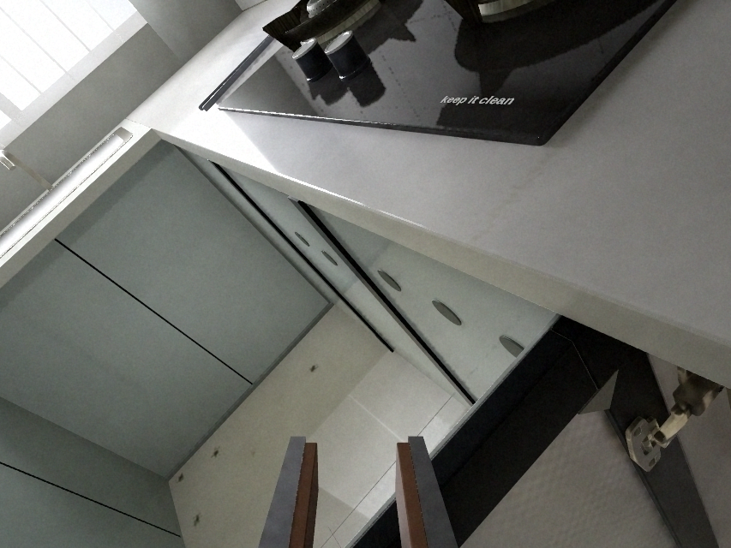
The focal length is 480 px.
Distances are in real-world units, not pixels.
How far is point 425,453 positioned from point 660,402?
265 millimetres

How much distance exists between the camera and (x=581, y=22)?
13.12 inches

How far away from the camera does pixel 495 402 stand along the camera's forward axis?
9.34 inches

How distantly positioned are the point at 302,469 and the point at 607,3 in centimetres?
36.7

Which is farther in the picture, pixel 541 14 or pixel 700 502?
pixel 700 502

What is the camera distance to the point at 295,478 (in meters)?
0.104

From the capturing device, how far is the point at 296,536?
0.090 meters

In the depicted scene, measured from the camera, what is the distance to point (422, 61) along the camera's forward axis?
0.450 m

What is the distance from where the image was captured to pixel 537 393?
0.236m

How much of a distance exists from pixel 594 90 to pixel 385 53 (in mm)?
296

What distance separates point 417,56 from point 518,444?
0.373 metres

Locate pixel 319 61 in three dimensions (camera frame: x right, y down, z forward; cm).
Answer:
(-5.8, -26.6, 59.2)

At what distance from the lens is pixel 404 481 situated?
10.5 centimetres

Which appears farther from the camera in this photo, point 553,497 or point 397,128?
point 397,128

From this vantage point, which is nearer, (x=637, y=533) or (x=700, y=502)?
(x=637, y=533)

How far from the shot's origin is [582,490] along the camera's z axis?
1.020ft

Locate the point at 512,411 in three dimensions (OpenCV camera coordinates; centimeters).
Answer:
(7.1, 6.6, 23.1)
